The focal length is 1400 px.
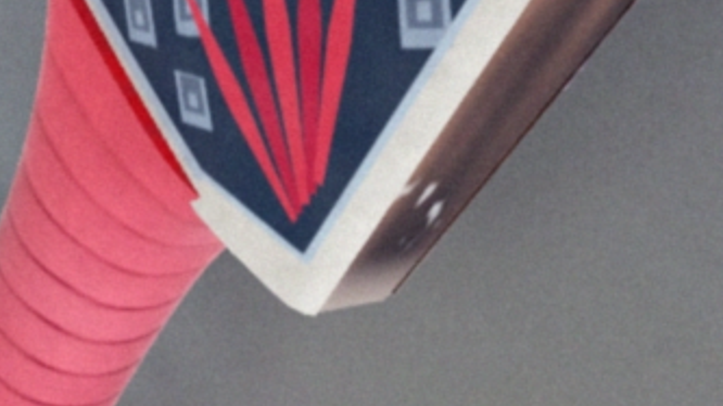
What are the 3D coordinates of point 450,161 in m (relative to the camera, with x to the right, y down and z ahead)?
(0.012, -0.006, 0.190)

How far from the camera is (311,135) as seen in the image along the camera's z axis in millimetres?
195

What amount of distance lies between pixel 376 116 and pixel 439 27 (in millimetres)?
17

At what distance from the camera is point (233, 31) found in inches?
8.10

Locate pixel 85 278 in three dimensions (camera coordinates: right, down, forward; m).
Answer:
(-0.049, 0.013, 0.247)

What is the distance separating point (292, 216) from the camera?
20.1 cm

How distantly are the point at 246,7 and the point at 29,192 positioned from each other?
0.069 m

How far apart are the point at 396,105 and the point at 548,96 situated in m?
0.022

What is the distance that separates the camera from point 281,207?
0.203 metres

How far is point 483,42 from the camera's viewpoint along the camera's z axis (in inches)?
6.73

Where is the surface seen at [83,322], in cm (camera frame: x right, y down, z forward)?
(-5.1, 2.2, 25.5)

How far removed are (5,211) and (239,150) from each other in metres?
0.074

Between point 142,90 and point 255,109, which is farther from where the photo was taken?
point 142,90

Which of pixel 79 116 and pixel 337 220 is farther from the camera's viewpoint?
pixel 79 116

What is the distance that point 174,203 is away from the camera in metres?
0.222

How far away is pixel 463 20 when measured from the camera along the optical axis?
171 millimetres

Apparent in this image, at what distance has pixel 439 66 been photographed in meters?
0.175

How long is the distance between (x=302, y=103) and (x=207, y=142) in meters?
0.024

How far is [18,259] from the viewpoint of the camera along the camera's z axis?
0.257 meters

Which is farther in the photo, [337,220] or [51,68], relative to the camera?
[51,68]

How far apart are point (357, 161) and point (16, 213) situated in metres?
0.092
